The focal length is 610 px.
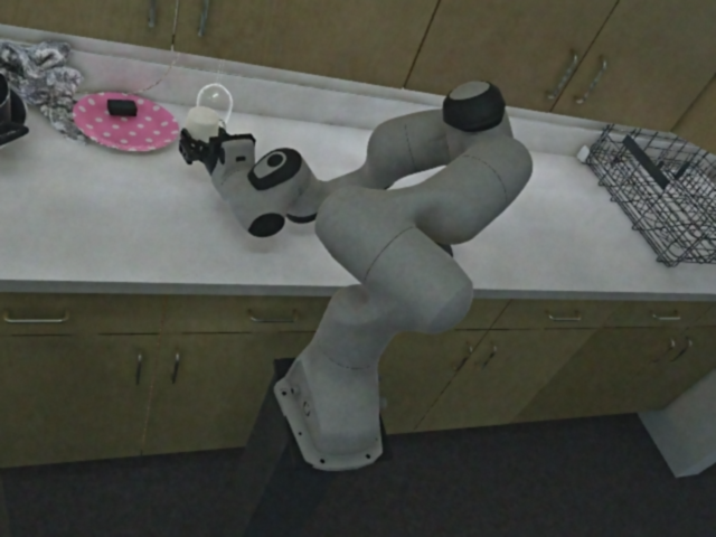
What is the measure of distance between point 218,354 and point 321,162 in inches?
21.24

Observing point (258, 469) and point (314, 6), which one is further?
point (258, 469)

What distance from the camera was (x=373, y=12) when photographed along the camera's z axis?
3.630ft

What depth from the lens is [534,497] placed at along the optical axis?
2.10 meters

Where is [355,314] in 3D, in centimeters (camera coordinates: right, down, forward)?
(-0.4, 6.7, 87.9)

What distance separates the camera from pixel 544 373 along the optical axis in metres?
1.90

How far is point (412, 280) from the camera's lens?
0.79 m

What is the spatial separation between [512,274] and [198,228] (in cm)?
74.6

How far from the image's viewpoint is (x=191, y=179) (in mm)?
1352

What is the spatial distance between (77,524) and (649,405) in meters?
2.00

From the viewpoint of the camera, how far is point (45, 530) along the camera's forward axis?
1563mm

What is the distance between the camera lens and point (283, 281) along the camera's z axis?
1.23 m

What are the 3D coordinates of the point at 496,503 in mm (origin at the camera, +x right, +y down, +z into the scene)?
(460, 784, 2035)

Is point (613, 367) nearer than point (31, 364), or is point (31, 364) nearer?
point (31, 364)

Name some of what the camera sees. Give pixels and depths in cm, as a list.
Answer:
- dish rack [647,160]: 176.9 cm
- door [473,394]: 188.1 cm

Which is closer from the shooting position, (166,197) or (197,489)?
(166,197)

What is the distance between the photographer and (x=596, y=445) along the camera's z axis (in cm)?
235.1

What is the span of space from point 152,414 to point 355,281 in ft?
2.10
